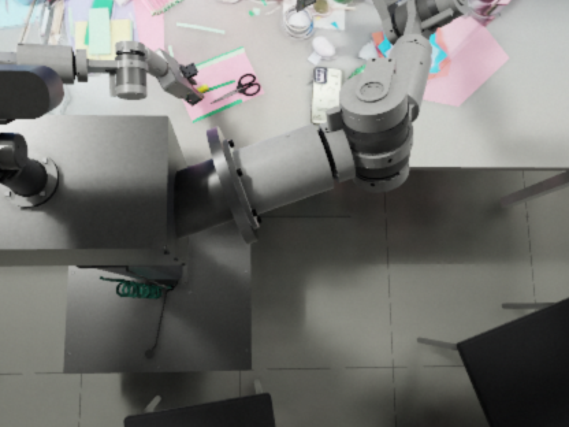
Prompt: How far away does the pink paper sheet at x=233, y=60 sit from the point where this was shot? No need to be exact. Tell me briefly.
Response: About 1.4 meters.

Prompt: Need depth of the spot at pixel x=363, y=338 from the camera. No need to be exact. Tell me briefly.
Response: Somewhere near 2.0 meters.

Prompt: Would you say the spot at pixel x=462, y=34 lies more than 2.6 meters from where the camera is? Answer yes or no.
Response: no

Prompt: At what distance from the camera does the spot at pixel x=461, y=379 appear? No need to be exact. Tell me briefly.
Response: It's roughly 2.0 meters from the lens.

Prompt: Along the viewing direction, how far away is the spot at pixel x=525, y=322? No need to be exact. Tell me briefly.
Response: The camera is 1.6 meters from the spot at pixel x=525, y=322.

